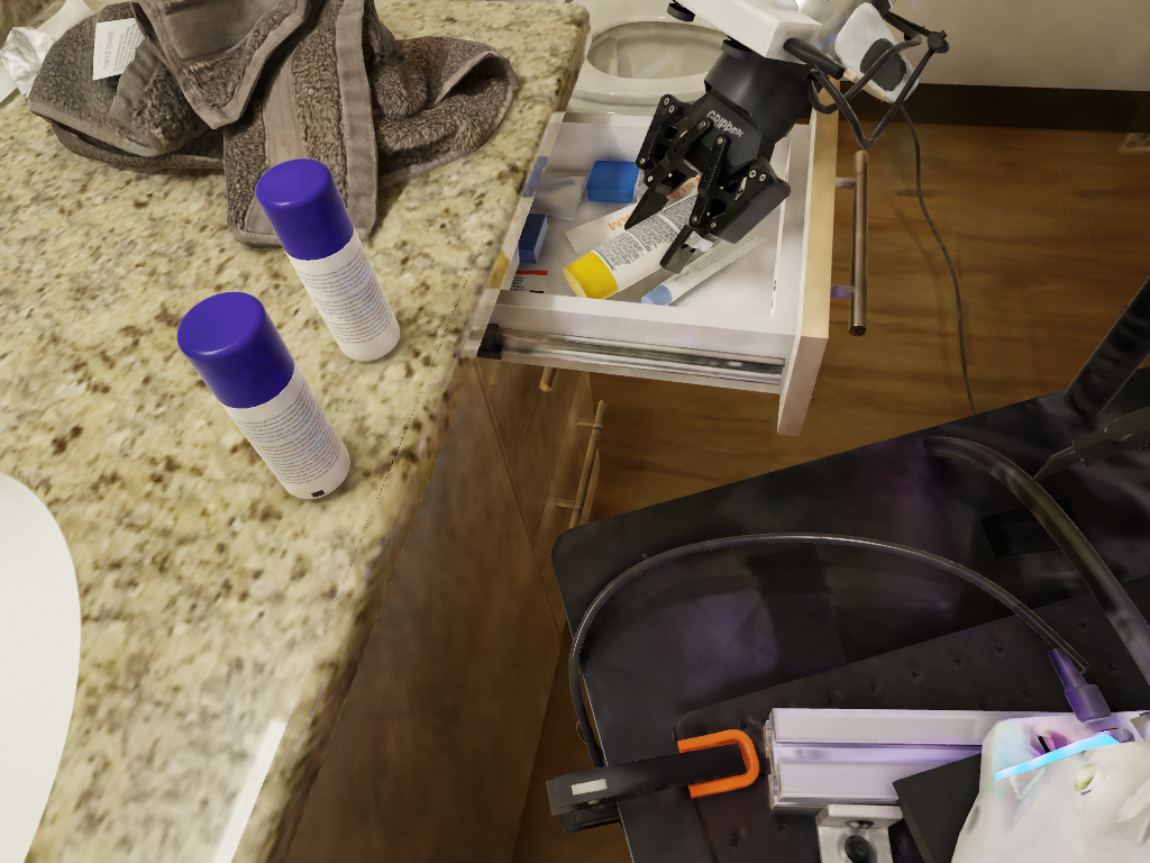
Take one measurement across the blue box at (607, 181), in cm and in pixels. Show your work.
Real size ≈ 4.7 cm
Endpoints: (587, 180), (638, 183)
Size in pixels = √((638 - 587)² + (183 - 180)²) = 51 px
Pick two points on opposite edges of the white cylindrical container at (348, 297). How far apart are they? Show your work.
Real size ≈ 3.6 cm
Endpoints: (319, 311), (379, 283)
Size in pixels = √((379 - 319)² + (311 - 283)²) = 66 px
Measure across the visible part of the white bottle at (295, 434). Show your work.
Real size ≈ 3.6 cm
Endpoints: (259, 456), (326, 416)
Size in pixels = √((326 - 259)² + (456 - 416)²) = 78 px
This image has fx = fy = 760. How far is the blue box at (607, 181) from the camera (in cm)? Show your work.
Distance = focal length · real size / size in pixels = 760 · 4.7 / 51 = 70.0 cm
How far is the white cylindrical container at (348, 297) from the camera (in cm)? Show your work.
Distance = focal length · real size / size in pixels = 760 · 3.6 / 66 = 41.5 cm
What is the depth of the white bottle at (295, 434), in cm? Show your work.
Distance = focal length · real size / size in pixels = 760 · 3.6 / 78 = 35.1 cm
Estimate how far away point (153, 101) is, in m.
0.524
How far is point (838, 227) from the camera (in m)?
1.666
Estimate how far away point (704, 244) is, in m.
0.572
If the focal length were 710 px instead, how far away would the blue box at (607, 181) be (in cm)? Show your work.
Distance = focal length · real size / size in pixels = 710 · 4.7 / 51 = 65.4 cm
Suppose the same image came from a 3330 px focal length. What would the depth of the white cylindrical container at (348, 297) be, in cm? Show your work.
Distance = focal length · real size / size in pixels = 3330 · 3.6 / 66 = 181.6 cm
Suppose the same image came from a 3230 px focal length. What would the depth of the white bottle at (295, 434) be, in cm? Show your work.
Distance = focal length · real size / size in pixels = 3230 · 3.6 / 78 = 149.1 cm
